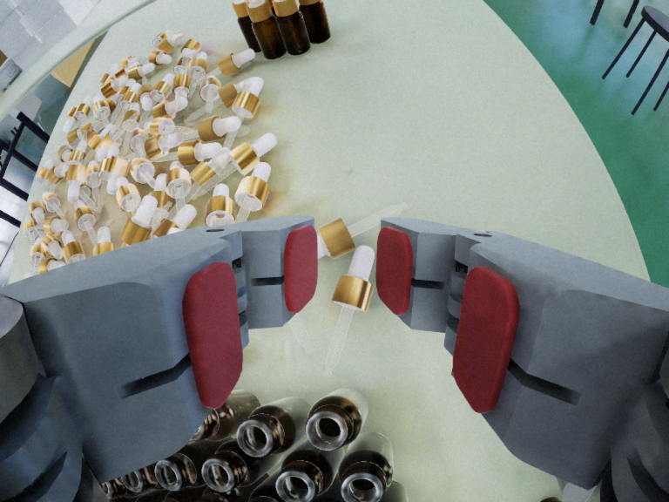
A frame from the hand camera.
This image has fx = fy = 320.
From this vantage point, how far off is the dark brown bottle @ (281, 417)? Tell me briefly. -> Maybe 4.8 inches.
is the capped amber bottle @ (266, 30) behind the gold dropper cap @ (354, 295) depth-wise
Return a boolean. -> true
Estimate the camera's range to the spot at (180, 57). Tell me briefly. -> It's roughly 10.9 inches from the lens.
